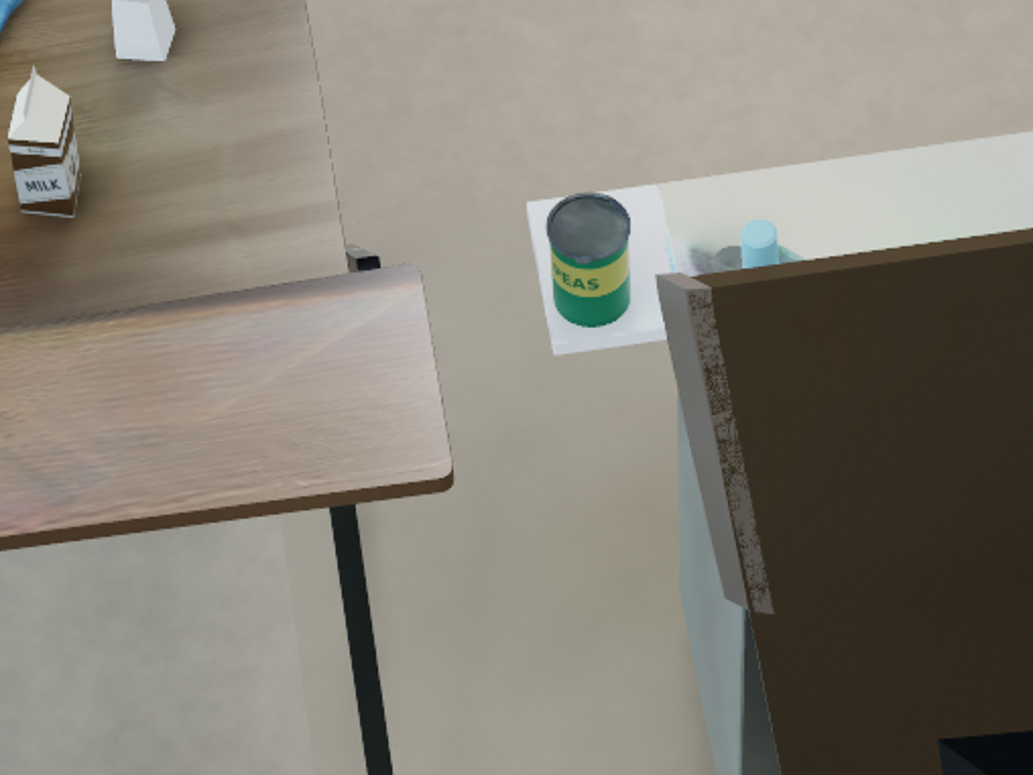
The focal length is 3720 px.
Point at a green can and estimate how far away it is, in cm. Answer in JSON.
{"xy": [598, 228], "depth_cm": 262.6}
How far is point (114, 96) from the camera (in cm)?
260.0
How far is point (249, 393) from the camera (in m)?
2.323
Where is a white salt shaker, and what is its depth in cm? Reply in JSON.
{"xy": [151, 13], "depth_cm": 257.8}
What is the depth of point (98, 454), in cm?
230.1
